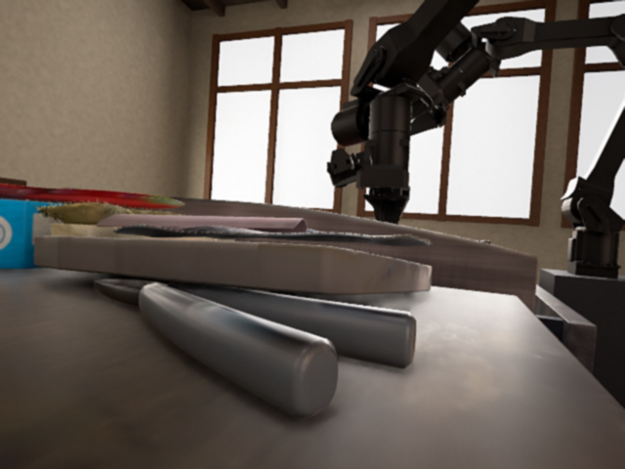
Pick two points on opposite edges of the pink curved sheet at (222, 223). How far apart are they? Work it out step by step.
True size ≈ 10.5 cm
Opposite edges: (99, 221), (306, 226)
Apparent size = √((306 - 99)² + (226 - 221)²) = 207 px
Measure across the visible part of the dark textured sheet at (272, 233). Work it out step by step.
True size ≈ 16.8 cm
Opposite edges: (117, 228), (429, 240)
Apparent size = √((429 - 117)² + (240 - 228)²) = 312 px
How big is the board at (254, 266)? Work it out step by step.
True size ≈ 21.3 cm
Opposite edges: (34, 254), (431, 276)
Apparent size = √((431 - 34)² + (276 - 254)²) = 398 px
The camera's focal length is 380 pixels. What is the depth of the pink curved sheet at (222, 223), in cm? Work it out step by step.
Distance from the camera = focal length · true size / apparent size = 380 · 10.5 / 207 = 19.3 cm
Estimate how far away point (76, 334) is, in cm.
12.7
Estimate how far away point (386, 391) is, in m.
0.098
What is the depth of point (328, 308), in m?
0.120
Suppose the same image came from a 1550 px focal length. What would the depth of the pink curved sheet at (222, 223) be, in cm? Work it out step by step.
Distance from the camera = focal length · true size / apparent size = 1550 · 10.5 / 207 = 78.6 cm
